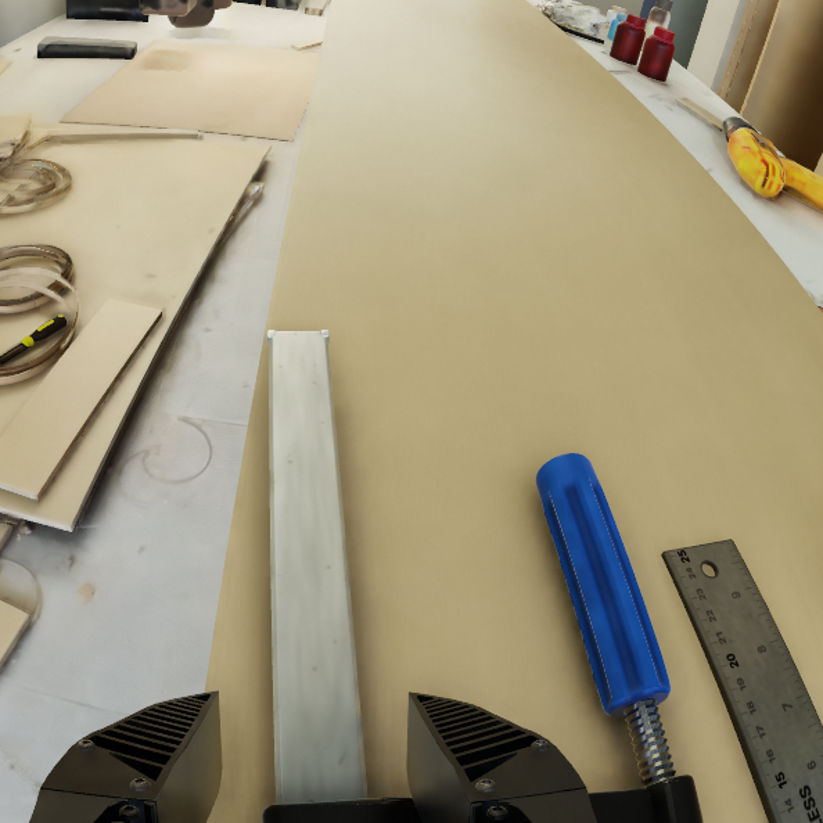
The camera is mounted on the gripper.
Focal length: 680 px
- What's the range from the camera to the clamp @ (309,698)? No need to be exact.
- 0.18 m.
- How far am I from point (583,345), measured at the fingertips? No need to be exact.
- 0.25 m.
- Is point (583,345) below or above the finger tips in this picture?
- Above.
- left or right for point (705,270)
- Right.
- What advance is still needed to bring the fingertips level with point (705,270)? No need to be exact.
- 0.24 m.
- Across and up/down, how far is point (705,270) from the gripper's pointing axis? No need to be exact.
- 0.28 m to the right; 0.20 m up.
